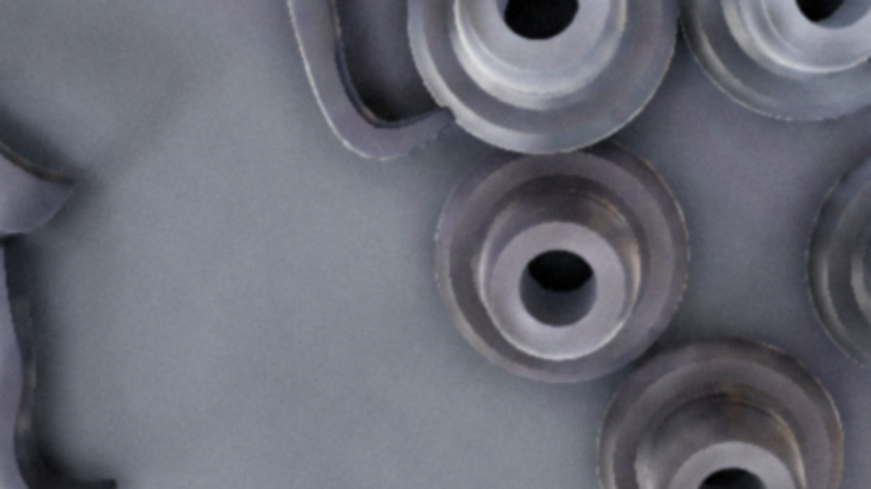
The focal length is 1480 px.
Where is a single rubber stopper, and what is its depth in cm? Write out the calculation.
Pixel: (481, 247)
Edges: (435, 272), (689, 252)
Size in pixels = sqrt((689 - 435)^2 + (272 - 252)^2) = 255 px
True size ≈ 3.3 cm
Distance = focal length * true size / size in pixels = 1480 * 3.3 / 255 = 19.2 cm
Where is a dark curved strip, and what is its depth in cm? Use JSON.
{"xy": [4, 367], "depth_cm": 19.4}
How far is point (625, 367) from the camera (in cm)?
19.8
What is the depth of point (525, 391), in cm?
20.0
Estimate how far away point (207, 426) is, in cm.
20.4
